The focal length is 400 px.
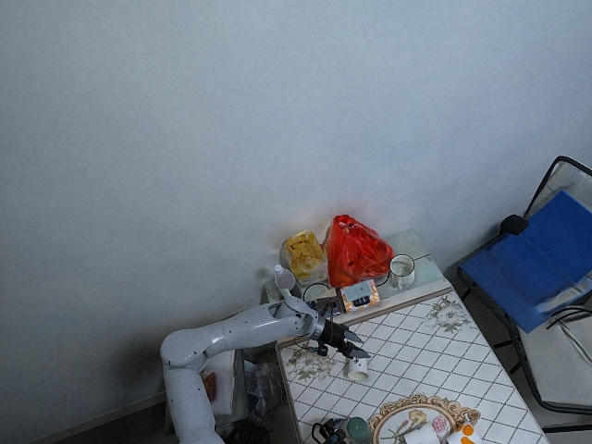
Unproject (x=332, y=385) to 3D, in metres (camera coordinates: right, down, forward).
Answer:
(0.129, 0.576, 1.419)

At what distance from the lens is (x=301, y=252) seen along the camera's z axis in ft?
4.992

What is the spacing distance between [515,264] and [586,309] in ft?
1.001

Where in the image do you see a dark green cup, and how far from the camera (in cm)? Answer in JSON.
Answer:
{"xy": [357, 425], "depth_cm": 122.2}

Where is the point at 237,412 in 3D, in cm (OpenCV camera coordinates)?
(-25.5, 82.6, 174.7)

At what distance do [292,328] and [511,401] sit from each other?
734 mm

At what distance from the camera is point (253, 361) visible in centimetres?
208.0

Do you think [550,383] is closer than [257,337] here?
No

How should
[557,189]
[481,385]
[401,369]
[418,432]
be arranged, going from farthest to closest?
[557,189] > [401,369] > [481,385] > [418,432]

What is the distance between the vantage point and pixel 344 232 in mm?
1480

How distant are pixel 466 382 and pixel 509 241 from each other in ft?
2.659

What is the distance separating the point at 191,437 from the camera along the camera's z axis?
89.1 cm

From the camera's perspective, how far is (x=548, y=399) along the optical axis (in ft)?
4.858

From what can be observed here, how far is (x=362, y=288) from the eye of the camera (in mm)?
1551

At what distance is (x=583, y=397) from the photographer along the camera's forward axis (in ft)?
4.752

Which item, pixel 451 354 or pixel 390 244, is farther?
pixel 390 244

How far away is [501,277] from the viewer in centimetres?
177.2

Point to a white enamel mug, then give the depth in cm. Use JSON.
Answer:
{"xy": [404, 272], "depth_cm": 161.3}

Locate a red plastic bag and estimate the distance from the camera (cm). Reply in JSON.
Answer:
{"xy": [374, 256], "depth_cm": 153.3}

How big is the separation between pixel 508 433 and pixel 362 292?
0.623 metres
